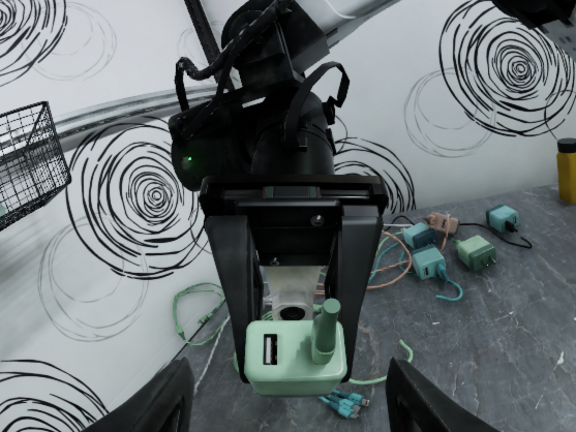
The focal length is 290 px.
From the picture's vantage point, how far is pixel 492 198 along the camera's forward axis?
47.0 cm

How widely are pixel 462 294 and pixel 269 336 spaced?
0.297 m

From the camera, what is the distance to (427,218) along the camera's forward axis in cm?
40.0

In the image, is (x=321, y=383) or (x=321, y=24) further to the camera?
(x=321, y=24)

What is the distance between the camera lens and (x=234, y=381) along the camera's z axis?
321 millimetres

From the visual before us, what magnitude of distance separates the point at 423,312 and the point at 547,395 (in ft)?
0.596

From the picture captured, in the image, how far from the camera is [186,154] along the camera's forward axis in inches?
8.68

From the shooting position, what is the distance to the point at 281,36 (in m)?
0.165

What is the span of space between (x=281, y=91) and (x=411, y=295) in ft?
0.960

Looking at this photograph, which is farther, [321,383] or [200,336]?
[200,336]

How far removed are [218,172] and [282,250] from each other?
0.293 feet

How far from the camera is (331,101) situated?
0.218 meters

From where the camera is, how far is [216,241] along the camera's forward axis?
131mm

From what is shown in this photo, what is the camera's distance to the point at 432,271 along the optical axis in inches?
13.88

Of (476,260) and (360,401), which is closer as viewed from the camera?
(360,401)

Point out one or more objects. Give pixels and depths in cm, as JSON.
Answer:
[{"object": "green plug", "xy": [271, 372], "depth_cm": 9.8}, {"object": "green cable", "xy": [180, 330], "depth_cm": 45.6}, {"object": "black wire basket", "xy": [50, 115], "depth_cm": 20.1}, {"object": "yellow bottle", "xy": [573, 180], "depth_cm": 30.8}]

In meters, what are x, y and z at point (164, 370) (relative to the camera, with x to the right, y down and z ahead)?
(-0.040, 0.049, 0.079)

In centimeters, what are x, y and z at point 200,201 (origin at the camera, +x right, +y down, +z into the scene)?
(-4.7, -0.8, 15.0)
